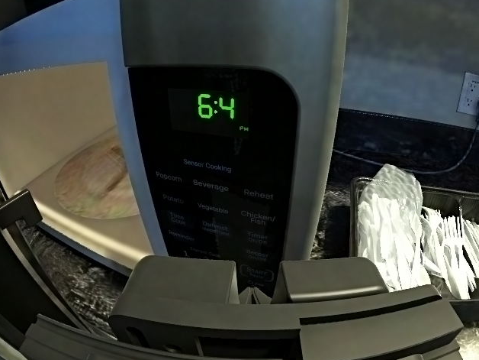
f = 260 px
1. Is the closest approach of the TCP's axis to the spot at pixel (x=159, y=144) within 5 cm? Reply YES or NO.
NO
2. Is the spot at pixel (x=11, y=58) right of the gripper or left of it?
left
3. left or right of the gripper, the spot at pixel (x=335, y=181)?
right
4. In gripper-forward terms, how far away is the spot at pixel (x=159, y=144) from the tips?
1.9 cm
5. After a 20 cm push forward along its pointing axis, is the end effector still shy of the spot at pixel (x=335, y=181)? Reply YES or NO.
YES
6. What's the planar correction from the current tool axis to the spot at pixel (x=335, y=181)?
right: 17.7 cm / down: 11.7 cm
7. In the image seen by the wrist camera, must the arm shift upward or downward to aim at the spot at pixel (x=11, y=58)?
up
